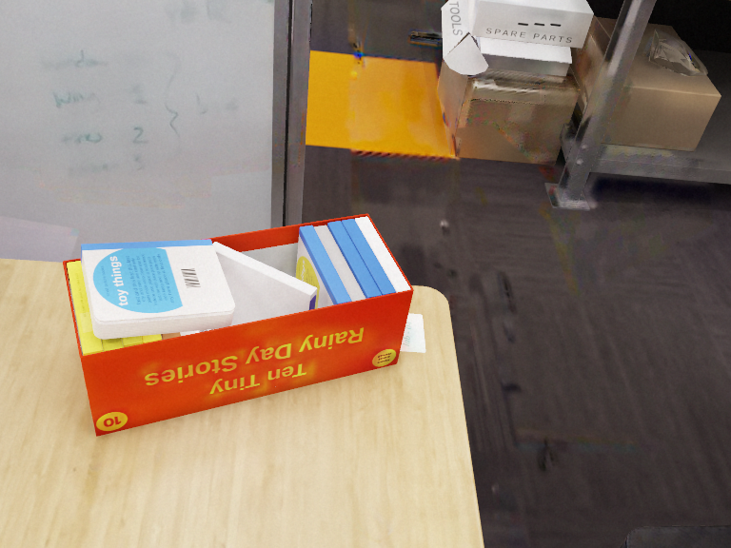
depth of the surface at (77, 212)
51.1 in.

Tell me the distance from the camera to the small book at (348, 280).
25.3 in.

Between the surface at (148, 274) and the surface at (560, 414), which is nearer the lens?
The surface at (148, 274).

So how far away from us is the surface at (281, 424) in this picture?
25.4 in.

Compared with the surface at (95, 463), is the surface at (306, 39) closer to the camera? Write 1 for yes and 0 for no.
0

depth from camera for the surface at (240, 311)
26.8 in.

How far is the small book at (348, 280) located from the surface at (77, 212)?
31.9 in.

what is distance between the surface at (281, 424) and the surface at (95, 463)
5.7 in.

